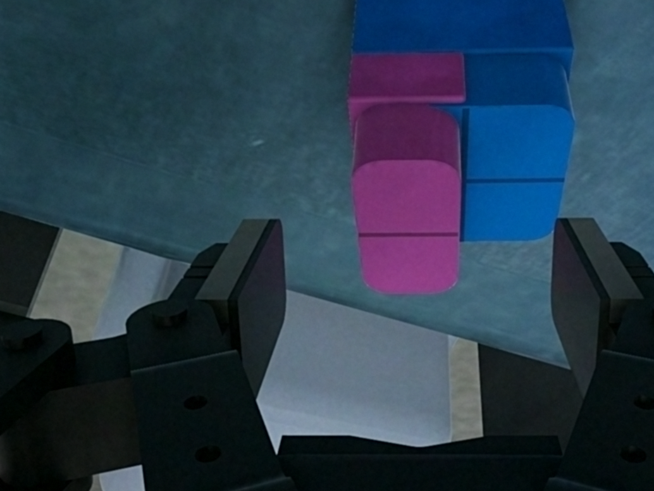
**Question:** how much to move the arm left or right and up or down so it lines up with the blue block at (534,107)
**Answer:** Move 3.0 centimeters to the right and 1.8 centimeters up.

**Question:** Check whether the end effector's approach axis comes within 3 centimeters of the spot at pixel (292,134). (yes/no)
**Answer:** no

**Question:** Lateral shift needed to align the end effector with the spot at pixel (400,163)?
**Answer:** Something like 0.4 centimeters to the left.

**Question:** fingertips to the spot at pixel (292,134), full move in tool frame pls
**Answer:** Measured from the fingertips in gripper coordinates, the spot at pixel (292,134) lies 4.7 centimeters to the left, 1.2 centimeters down and 14.6 centimeters forward.

